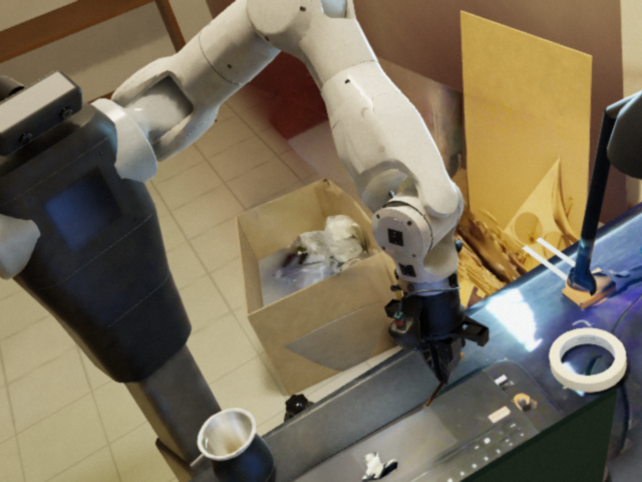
<question>Looking at this photo, what's the depth of the spot at (437, 309)?</question>
<answer>97.0cm.</answer>
<question>Looking at this photo, what's the depth of the white tape roll located at (595, 333)?</question>
<answer>112.9cm.</answer>
<question>Looking at this photo, what's the depth of the black cup located at (237, 429)?</question>
<answer>111.5cm.</answer>
